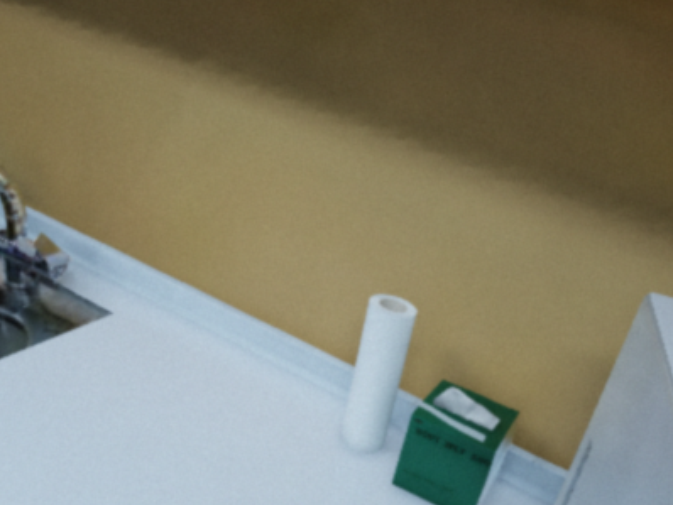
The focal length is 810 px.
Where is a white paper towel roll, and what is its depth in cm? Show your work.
Location: (357, 436)
Edges: (358, 452), (395, 295)
Size in pixels = sqrt((395 - 358)^2 + (452 - 295)^2) = 161 px
Actual size ≈ 22.5 cm
Depth = focal length * actual size / size in pixels = 810 * 22.5 / 161 = 113.2 cm
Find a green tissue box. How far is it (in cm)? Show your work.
Location: (437, 445)
Edges: (427, 501), (474, 392)
Size in pixels = sqrt((474 - 427)^2 + (501 - 392)^2) = 119 px
Actual size ≈ 15.9 cm
Depth = focal length * actual size / size in pixels = 810 * 15.9 / 119 = 108.2 cm
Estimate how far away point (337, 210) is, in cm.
114.8
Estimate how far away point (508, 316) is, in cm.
107.6
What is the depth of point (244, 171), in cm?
120.4
